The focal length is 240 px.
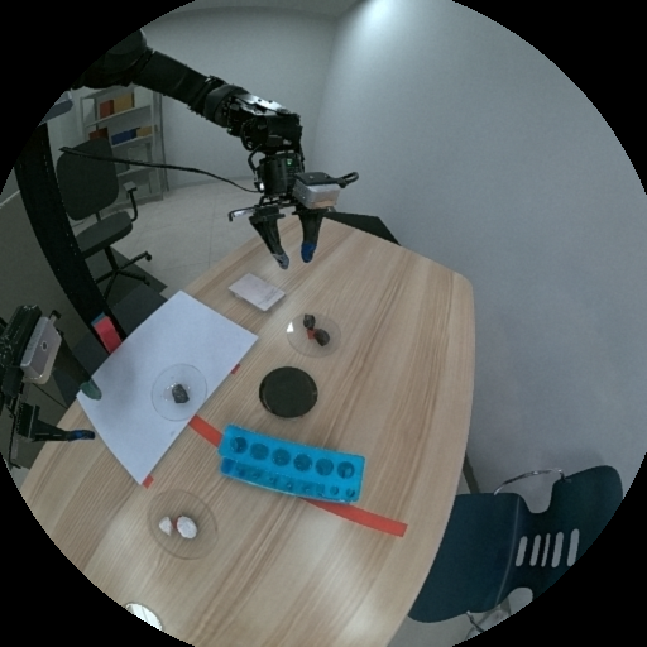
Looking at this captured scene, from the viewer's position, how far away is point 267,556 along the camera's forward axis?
18.2 centimetres

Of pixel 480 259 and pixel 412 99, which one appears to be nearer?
pixel 480 259

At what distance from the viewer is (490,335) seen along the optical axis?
81.5 centimetres

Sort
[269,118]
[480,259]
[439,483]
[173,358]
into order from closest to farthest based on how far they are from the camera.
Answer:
[269,118]
[439,483]
[173,358]
[480,259]

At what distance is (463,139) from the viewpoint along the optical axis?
2.373ft

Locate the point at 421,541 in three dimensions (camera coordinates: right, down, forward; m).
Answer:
(0.131, 0.292, 0.207)

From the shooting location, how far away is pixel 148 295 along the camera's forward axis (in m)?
0.691

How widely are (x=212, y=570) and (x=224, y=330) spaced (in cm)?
36.6

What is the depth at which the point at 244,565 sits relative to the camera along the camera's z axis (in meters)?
0.168

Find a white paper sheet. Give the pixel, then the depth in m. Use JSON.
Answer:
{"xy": [133, 364], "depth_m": 0.306}

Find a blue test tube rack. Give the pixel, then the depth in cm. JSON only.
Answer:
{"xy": [267, 459], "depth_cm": 20.5}

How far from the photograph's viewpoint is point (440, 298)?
0.535 m

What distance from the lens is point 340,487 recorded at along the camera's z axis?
197mm

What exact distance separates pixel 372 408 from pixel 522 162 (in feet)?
3.168

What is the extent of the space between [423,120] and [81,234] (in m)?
2.329

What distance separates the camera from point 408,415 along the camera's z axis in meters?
0.334

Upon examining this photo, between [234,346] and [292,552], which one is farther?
[234,346]

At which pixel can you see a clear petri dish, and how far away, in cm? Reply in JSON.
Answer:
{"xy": [204, 537], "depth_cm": 17.9}

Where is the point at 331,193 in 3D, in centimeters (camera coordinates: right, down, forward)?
(0.9, -14.0, 23.3)

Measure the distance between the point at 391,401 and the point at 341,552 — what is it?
0.768ft
